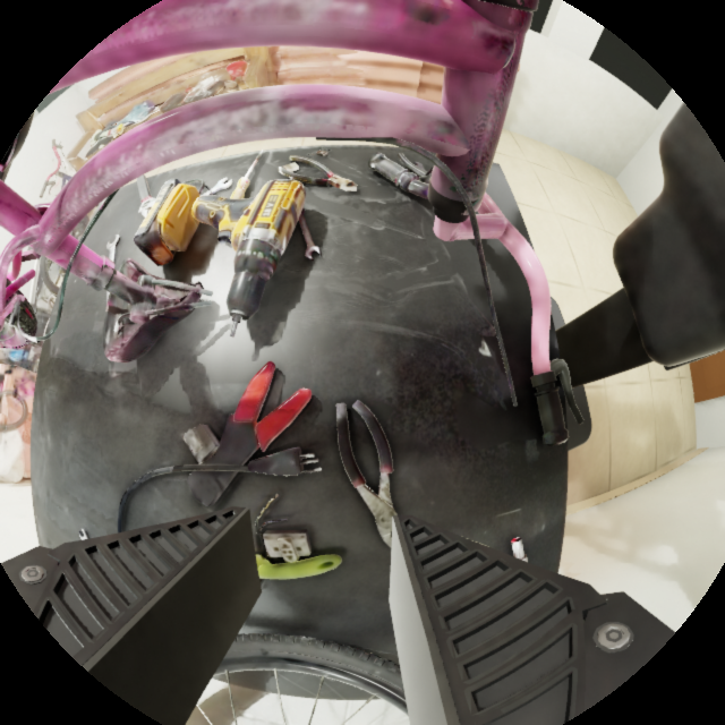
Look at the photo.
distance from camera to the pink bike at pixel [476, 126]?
108 millimetres.
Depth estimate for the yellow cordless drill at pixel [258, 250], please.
283 millimetres.
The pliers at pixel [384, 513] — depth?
264 millimetres.
